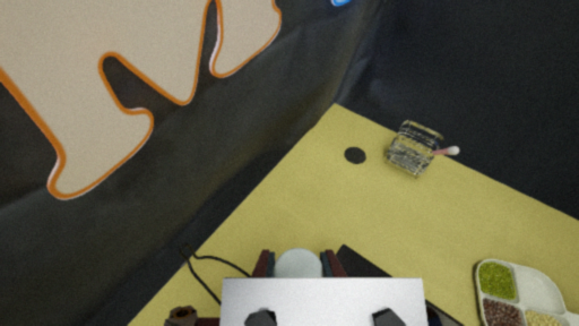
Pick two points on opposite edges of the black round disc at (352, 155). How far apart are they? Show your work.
Physical span ≈ 6.1 cm
Endpoints: (343, 155), (366, 155)
Span in the image = 366 − 343 = 23 px
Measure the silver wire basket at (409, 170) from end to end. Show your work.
Physical span ≈ 12.4 cm
Endpoints: (402, 172), (425, 126)
Span in the image = √((425 − 402)² + (172 − 126)²) = 51 px
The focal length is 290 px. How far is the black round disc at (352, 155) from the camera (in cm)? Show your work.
Depth = focal length × physical span ÷ span in the image = 290 × 6.1 ÷ 23 = 76.9 cm
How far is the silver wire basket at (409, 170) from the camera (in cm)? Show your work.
Depth = focal length × physical span ÷ span in the image = 290 × 12.4 ÷ 51 = 70.5 cm
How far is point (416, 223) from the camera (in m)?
0.678
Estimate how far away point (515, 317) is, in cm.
55.0
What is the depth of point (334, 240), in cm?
64.3
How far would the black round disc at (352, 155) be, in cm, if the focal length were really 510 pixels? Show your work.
Depth = focal length × physical span ÷ span in the image = 510 × 6.1 ÷ 23 = 135.3 cm
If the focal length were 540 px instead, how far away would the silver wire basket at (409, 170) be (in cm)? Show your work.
Depth = focal length × physical span ÷ span in the image = 540 × 12.4 ÷ 51 = 131.3 cm
